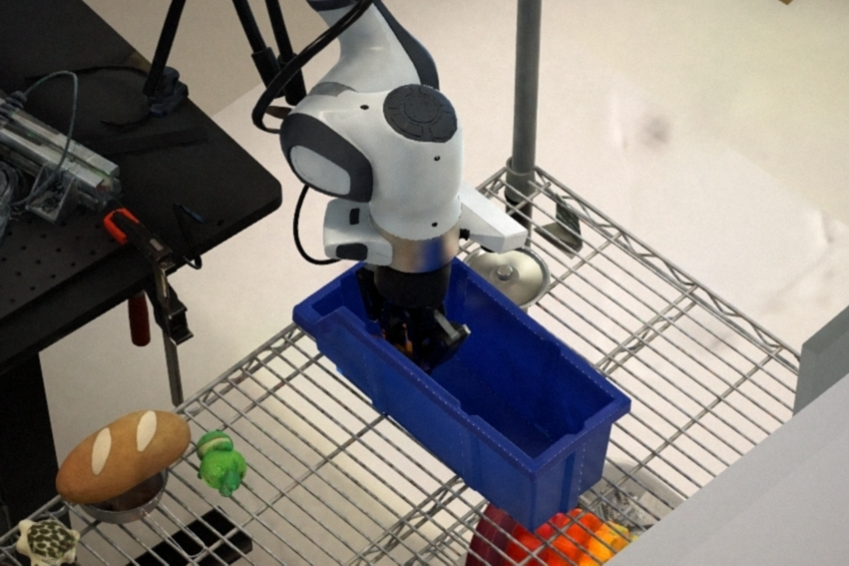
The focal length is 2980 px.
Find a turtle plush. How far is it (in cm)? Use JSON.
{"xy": [52, 543], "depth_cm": 288.4}
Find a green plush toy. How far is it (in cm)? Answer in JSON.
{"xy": [230, 472], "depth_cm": 294.9}
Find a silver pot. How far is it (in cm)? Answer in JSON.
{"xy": [142, 506], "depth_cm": 291.5}
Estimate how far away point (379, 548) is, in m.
2.92
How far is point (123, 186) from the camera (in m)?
3.19
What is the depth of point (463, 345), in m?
3.05
